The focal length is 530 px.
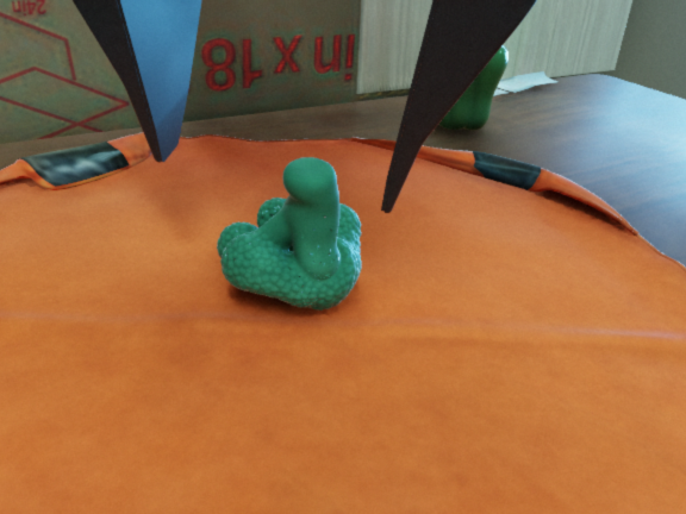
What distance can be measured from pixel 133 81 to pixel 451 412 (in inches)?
5.23

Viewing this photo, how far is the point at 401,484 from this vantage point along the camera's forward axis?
132 millimetres

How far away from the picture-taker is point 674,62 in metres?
0.593

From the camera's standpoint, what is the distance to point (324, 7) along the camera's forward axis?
13.99 inches

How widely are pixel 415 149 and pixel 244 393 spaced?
84mm

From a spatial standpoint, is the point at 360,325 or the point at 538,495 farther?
the point at 360,325

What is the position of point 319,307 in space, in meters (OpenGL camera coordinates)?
(-0.008, -0.017, -0.180)

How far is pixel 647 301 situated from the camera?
0.679 feet

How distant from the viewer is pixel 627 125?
393 mm

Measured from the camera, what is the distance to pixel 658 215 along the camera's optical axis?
0.274 meters

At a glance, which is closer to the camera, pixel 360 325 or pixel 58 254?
pixel 360 325

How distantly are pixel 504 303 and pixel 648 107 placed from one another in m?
0.330

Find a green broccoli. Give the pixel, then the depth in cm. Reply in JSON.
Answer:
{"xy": [298, 245], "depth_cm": 16.8}

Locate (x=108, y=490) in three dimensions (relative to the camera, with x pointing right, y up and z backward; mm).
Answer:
(-55, -55, -124)

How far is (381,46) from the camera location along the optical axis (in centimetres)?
38.9

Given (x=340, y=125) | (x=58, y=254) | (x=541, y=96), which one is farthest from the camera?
(x=541, y=96)

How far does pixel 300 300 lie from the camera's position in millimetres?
171

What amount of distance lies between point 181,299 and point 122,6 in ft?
0.305
